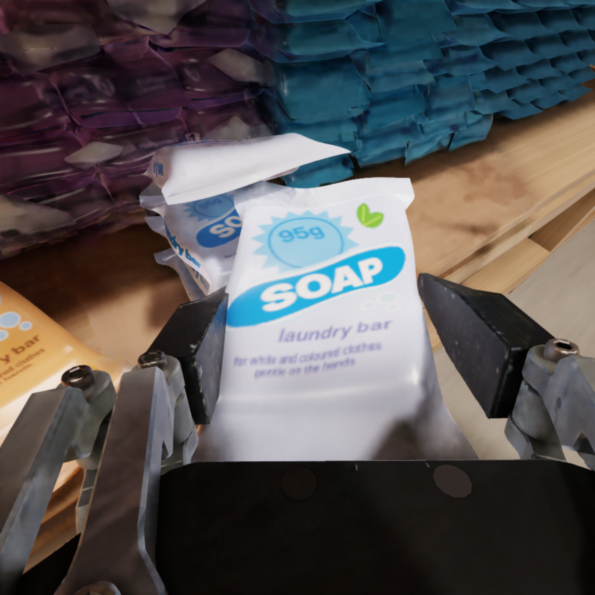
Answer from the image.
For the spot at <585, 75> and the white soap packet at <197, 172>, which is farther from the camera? the spot at <585, 75>
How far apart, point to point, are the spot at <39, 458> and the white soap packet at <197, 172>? approximately 13.2 cm
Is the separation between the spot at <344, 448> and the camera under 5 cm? no
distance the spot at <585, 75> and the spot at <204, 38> approximately 72.0 cm
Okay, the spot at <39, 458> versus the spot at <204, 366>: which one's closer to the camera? the spot at <39, 458>
